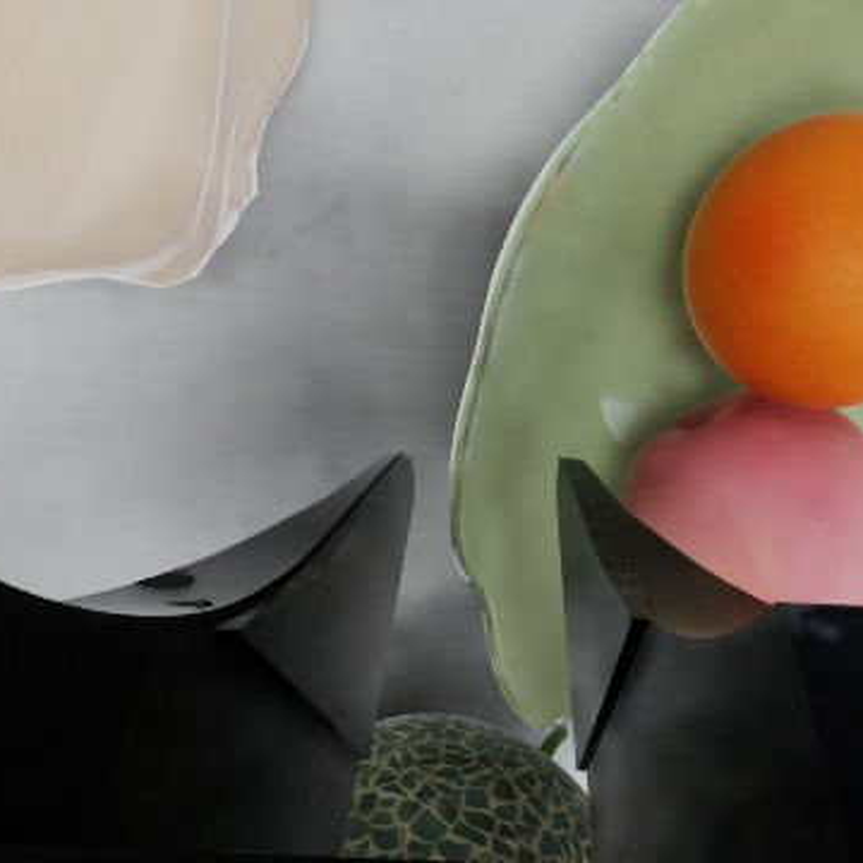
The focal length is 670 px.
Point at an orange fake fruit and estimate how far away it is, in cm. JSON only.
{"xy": [845, 212], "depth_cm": 14.7}
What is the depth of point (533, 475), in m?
0.20
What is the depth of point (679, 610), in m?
0.07
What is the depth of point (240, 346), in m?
0.17
